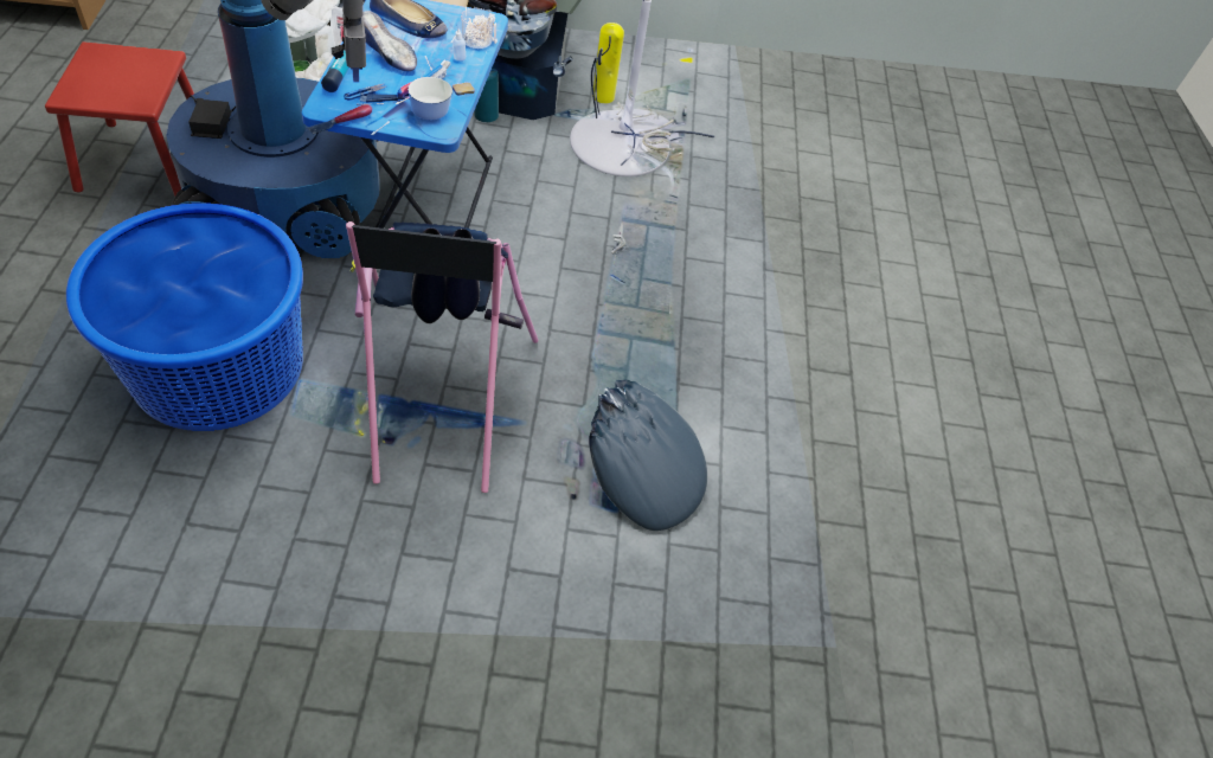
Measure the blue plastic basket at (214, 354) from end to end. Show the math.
True size ≈ 57.6 cm
Edge pixels: (184, 203), (184, 429)
Apparent size = 429 - 203 = 226 px
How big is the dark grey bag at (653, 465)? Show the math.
True size ≈ 36.1 cm
Edge pixels: (596, 408), (696, 508)
Apparent size = sqrt((696 - 596)^2 + (508 - 408)^2) = 141 px
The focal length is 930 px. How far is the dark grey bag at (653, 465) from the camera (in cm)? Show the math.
Depth = focal length * true size / apparent size = 930 * 36.1 / 141 = 238.1 cm
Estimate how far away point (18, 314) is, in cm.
252.2
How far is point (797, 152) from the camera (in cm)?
336.7
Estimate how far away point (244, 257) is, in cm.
231.6
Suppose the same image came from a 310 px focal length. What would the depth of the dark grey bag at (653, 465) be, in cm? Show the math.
Depth = focal length * true size / apparent size = 310 * 36.1 / 141 = 79.4 cm
